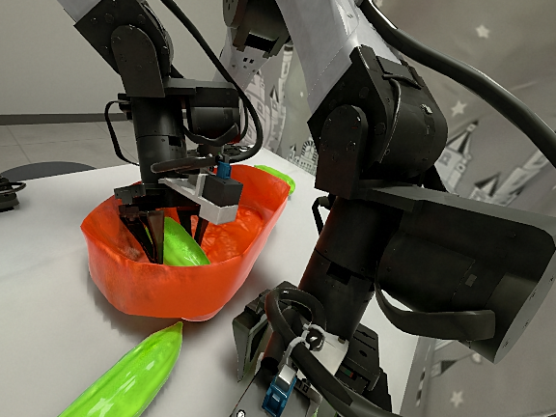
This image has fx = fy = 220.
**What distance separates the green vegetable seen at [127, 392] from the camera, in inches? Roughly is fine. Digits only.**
6

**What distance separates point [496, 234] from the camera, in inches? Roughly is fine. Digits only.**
4

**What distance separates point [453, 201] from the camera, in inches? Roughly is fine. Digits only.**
5

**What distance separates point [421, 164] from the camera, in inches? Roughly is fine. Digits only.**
6

